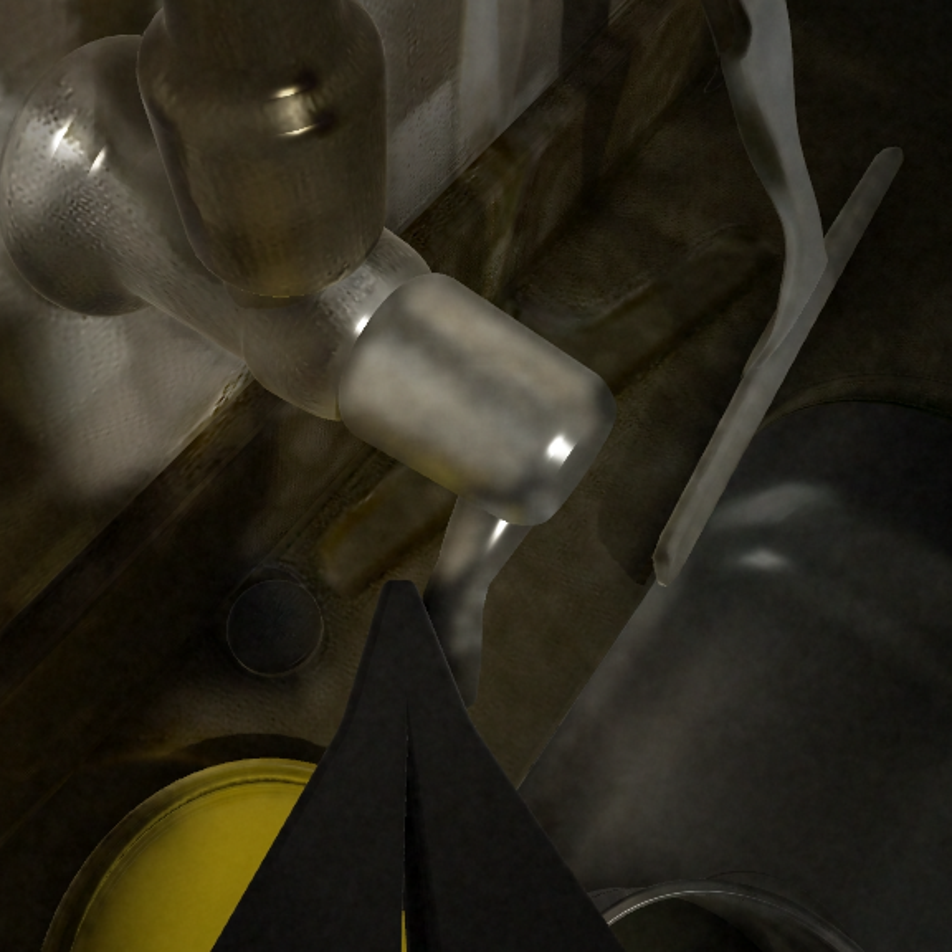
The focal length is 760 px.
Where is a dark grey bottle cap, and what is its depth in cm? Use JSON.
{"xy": [255, 632], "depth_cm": 24.0}
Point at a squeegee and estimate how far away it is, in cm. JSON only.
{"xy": [744, 23], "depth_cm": 19.9}
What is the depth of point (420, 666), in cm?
9.8
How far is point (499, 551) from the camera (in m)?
0.11
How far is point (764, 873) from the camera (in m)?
0.34
